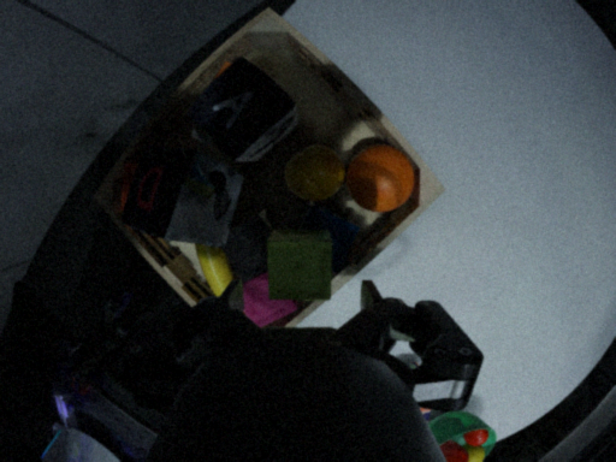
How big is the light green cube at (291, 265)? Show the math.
Physical size ≈ 5.4 cm
Endpoints: (267, 265), (331, 265)
Size in pixels = 331 − 267 = 64 px
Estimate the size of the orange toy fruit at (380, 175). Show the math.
Physical size ≈ 6.8 cm
Endpoints: (380, 144), (380, 211)
Size in pixels = 211 − 144 = 67 px
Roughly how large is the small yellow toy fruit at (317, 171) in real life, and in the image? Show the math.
Physical size ≈ 6.0 cm
Endpoints: (288, 186), (341, 160)
Size in pixels = √((341 − 288)² + (186 − 160)²) = 59 px
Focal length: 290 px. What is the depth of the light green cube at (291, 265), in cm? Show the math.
Distance from the camera = focal length × physical size / size in pixels = 290 × 5.4 / 64 = 24.5 cm
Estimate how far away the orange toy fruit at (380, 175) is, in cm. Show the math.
Distance from the camera = focal length × physical size / size in pixels = 290 × 6.8 / 67 = 29.4 cm
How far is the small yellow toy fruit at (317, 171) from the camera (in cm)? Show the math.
Distance from the camera = focal length × physical size / size in pixels = 290 × 6.0 / 59 = 29.5 cm
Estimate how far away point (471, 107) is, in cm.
32.0
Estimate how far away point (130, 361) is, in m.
0.086
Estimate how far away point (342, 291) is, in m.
0.365
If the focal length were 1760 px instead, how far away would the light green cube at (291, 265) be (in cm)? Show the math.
Distance from the camera = focal length × physical size / size in pixels = 1760 × 5.4 / 64 = 148.5 cm
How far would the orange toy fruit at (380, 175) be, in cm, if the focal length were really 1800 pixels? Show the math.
Distance from the camera = focal length × physical size / size in pixels = 1800 × 6.8 / 67 = 182.7 cm
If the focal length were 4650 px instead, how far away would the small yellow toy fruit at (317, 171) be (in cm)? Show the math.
Distance from the camera = focal length × physical size / size in pixels = 4650 × 6.0 / 59 = 472.9 cm
